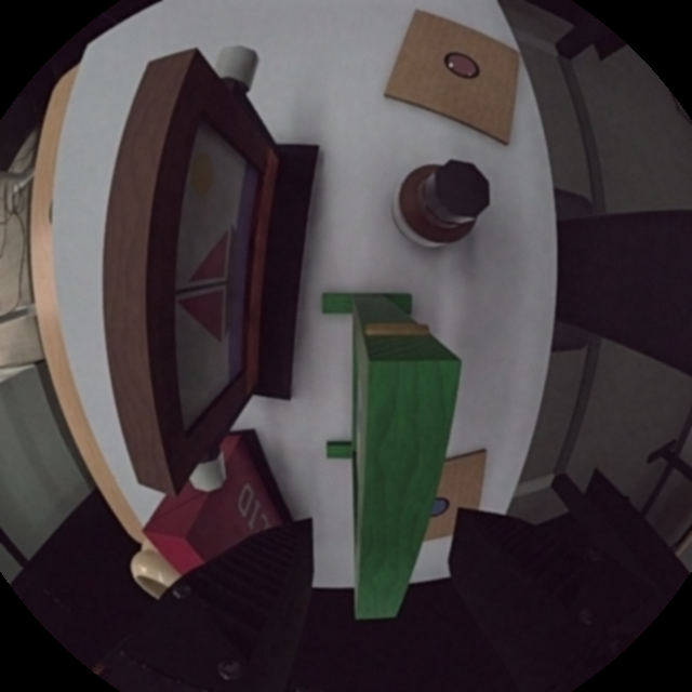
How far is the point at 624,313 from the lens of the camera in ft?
0.757

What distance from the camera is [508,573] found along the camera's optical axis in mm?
42

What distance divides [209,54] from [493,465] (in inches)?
18.84

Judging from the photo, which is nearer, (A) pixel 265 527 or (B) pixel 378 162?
(B) pixel 378 162

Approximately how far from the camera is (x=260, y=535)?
2.44 inches

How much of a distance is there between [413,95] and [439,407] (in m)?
0.221

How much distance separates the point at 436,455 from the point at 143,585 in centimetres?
38.8

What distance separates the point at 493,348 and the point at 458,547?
0.575 ft

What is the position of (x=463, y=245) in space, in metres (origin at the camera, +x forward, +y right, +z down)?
(0.188, 0.086, -0.073)

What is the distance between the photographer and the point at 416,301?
0.654 feet

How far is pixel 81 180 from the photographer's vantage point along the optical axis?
0.161m

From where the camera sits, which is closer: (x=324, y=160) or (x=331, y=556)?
(x=324, y=160)

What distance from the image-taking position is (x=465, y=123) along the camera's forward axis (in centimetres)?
15.6

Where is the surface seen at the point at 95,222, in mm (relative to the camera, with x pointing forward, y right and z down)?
(176, -235, -116)

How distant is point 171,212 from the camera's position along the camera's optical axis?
0.068m

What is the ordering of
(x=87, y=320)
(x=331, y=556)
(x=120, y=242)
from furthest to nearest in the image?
(x=331, y=556)
(x=87, y=320)
(x=120, y=242)

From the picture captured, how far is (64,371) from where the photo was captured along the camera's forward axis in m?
0.242
